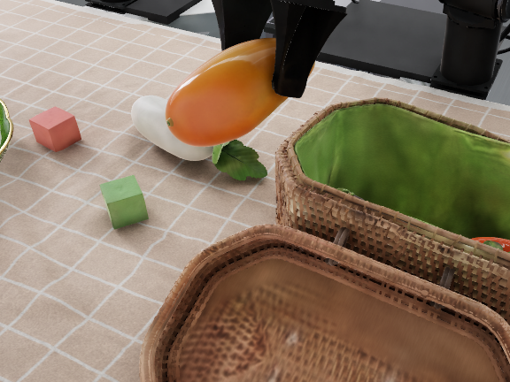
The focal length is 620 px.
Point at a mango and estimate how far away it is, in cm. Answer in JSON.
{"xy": [226, 85], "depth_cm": 42.9}
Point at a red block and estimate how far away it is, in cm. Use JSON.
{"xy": [53, 136], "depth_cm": 69.1}
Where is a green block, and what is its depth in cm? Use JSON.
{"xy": [127, 195], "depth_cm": 59.8}
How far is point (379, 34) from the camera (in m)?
0.952
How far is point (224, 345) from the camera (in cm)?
45.9
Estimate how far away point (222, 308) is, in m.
0.474
